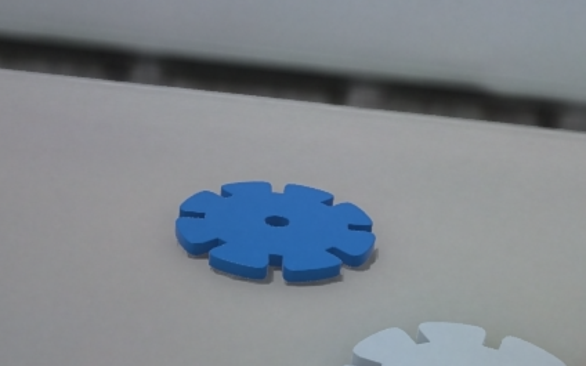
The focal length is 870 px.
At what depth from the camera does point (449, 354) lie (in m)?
0.114

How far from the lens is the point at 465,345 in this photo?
0.382 feet

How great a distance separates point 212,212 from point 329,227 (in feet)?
0.065

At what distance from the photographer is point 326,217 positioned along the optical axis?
0.149 meters

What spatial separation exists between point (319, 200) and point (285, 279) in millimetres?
26

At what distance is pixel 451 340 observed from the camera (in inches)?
4.62

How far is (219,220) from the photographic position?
145mm

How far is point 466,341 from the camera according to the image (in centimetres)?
11.7

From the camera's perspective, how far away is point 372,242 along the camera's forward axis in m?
0.142

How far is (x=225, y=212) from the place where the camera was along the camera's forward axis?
5.82 inches

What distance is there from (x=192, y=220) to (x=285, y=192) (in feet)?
0.068

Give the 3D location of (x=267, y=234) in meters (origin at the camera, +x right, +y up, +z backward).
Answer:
(-0.004, -0.008, -0.142)

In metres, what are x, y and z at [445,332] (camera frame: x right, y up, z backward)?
(0.021, -0.020, -0.119)
